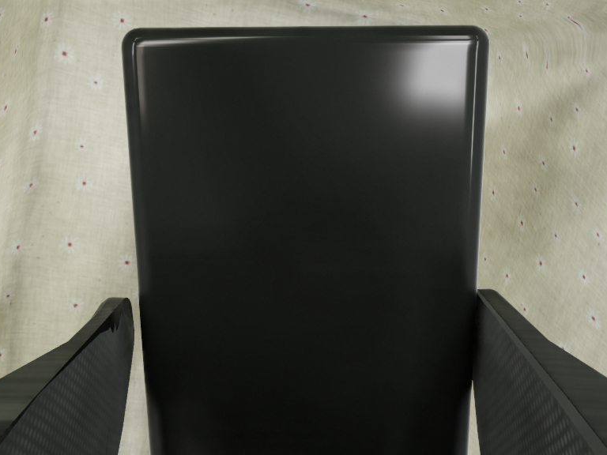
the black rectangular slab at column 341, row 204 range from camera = 13.0 cm
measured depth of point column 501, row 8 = 25.4 cm
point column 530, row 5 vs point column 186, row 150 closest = point column 186, row 150
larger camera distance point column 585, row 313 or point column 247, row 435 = point column 585, row 313
